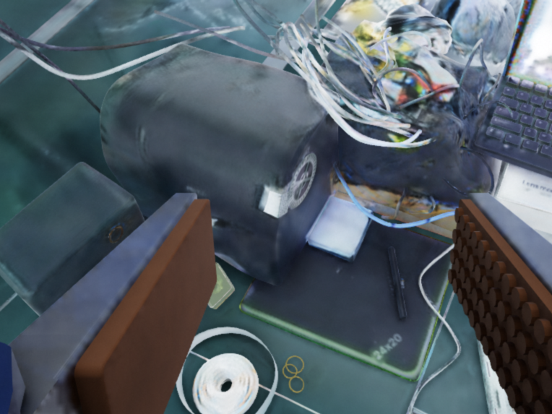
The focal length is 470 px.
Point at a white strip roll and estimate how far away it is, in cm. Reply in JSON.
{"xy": [247, 384], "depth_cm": 54.5}
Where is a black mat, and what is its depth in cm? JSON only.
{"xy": [355, 300], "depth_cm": 61.4}
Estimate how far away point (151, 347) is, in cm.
6.5
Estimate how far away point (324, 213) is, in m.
0.664
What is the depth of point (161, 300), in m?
0.069
